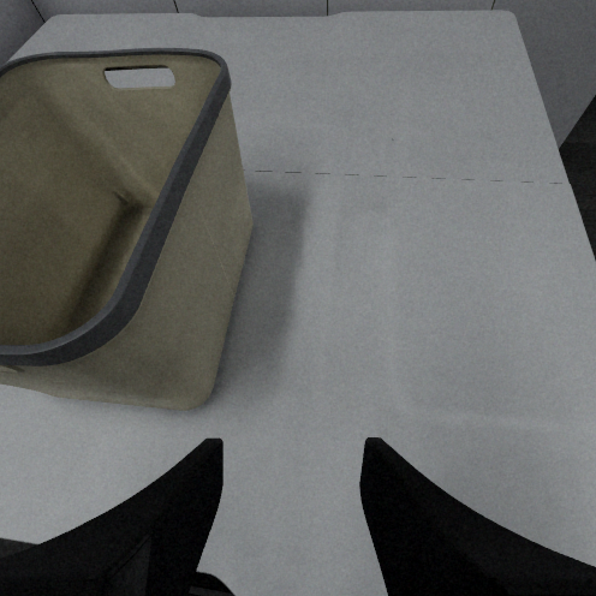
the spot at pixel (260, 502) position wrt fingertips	1.5 inches left, then 7.0 inches down, then 7.3 inches forward.
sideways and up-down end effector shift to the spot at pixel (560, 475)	10.8 inches right, then 5.8 inches down.
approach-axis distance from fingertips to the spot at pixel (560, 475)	7.1 inches.
